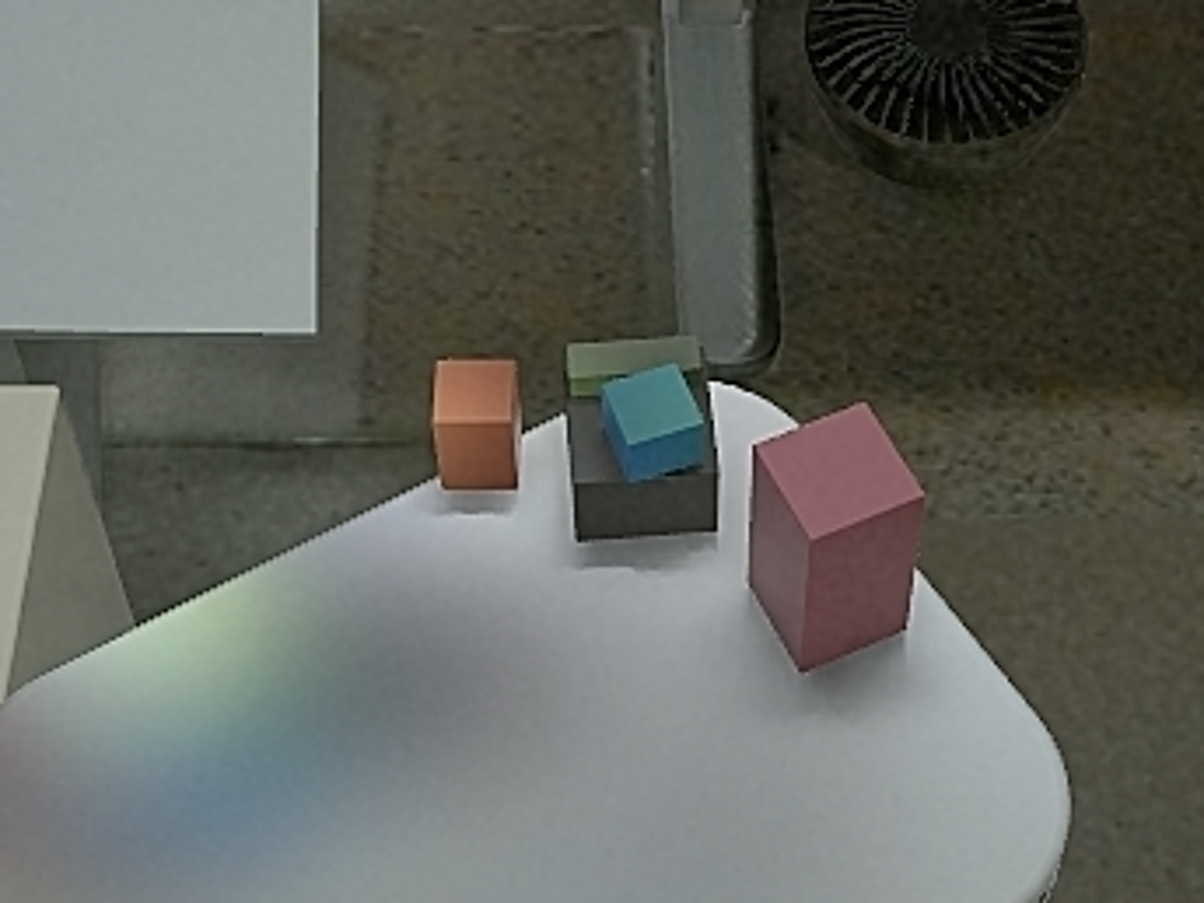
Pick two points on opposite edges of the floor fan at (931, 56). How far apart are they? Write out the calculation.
Real size ≈ 20.7 cm
Endpoints: (801, 56), (1087, 56)
Size in the image = 1087 - 801 = 286 px
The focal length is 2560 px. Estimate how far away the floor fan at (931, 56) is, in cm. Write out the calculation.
Distance from the camera = focal length * real size / size in the image = 2560 * 20.7 / 286 = 185.3 cm
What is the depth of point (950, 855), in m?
0.90
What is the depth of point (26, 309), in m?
1.43
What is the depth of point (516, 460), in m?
0.98
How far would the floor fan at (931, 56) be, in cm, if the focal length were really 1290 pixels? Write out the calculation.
Distance from the camera = focal length * real size / size in the image = 1290 * 20.7 / 286 = 93.4 cm
